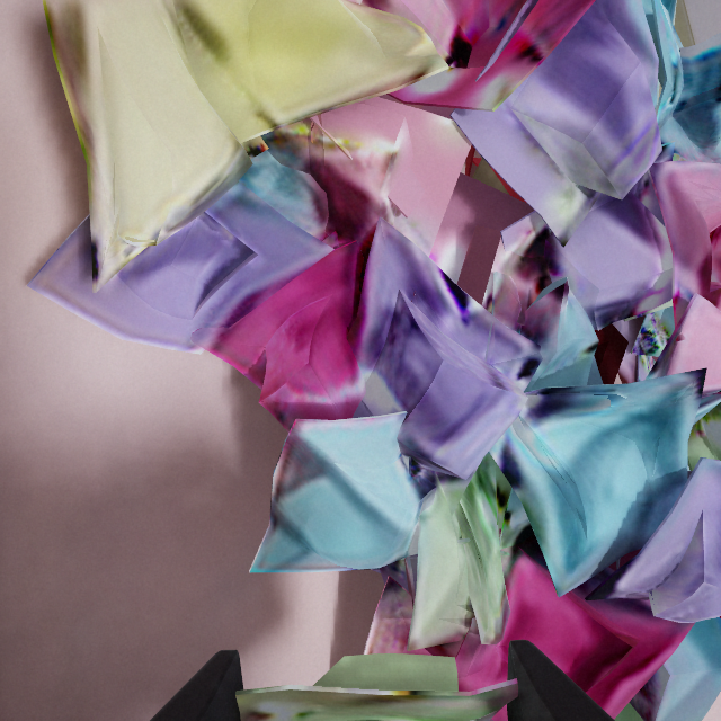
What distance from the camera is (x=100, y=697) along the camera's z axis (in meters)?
0.146

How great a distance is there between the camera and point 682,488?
0.533 ft

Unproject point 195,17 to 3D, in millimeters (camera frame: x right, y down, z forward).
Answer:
(-34, -71, 139)

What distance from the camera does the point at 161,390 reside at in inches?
6.33

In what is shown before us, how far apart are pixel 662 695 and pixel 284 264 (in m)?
0.148

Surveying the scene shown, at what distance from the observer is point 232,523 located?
17.3 cm

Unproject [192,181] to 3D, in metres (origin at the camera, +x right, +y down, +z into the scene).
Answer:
(-0.030, -0.031, 0.118)

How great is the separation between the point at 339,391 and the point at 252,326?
2.6cm

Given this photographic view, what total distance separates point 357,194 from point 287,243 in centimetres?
2.1

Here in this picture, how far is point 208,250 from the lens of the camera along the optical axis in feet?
0.519

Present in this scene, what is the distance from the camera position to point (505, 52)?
0.485 ft

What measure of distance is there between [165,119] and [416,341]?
73 millimetres

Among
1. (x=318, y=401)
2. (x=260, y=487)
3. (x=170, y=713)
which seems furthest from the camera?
(x=260, y=487)

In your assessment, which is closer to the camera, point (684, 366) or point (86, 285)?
point (86, 285)

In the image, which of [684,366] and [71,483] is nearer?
[71,483]

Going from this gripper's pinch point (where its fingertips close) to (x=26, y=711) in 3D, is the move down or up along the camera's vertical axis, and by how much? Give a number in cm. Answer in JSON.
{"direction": "down", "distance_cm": 2.2}

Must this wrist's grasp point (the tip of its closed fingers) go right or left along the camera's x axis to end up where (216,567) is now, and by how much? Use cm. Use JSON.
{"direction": "left", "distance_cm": 3.8}

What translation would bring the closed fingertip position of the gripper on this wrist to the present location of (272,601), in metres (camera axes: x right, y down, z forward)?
(-0.026, 0.016, 0.077)

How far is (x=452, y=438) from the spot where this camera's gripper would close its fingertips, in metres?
0.059

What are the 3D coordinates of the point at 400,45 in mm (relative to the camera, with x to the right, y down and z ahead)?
(8, -66, 141)

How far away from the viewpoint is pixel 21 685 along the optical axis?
135mm

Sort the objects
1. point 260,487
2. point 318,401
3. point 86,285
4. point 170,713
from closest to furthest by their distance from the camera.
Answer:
point 170,713
point 86,285
point 318,401
point 260,487

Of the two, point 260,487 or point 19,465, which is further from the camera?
point 260,487

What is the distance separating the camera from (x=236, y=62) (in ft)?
0.458

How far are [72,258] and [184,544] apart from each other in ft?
0.239

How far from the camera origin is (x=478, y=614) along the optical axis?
16.6 cm

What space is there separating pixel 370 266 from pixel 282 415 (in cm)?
4.2
